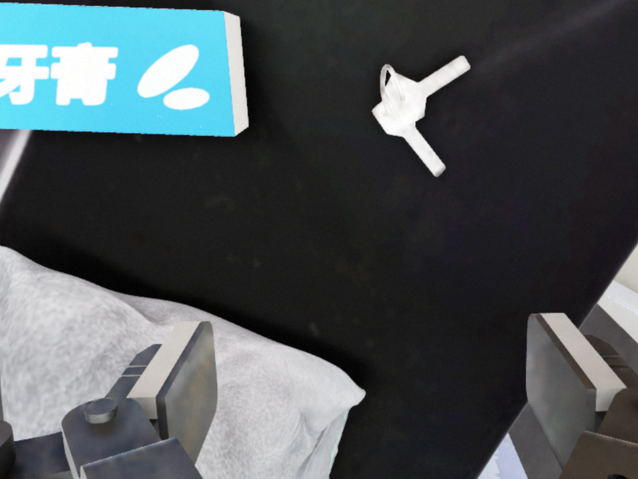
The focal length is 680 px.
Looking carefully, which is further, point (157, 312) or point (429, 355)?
point (429, 355)

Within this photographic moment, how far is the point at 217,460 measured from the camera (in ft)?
1.127

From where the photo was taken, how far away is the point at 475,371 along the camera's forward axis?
35.4 centimetres

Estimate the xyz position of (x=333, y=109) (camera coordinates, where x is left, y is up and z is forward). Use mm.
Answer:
(-7, 62, 321)

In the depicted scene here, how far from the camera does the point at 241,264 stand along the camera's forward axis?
0.344m

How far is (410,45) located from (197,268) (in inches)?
5.98

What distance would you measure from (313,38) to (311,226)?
9.1cm

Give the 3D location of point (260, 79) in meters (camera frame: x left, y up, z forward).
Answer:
(0.028, 0.076, 0.319)

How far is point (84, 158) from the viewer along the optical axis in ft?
1.090

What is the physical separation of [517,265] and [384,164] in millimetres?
84

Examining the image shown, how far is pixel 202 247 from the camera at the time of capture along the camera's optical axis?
13.46 inches

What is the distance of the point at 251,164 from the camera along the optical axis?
0.330 m

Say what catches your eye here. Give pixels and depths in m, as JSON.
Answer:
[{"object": "metal keys", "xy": [401, 104], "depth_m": 0.314}]

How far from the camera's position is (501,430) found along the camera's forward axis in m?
0.362

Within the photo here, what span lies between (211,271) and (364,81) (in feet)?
0.400

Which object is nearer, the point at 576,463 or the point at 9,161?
the point at 576,463

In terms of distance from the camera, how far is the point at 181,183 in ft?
1.095

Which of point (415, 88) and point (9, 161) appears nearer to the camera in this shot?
point (415, 88)
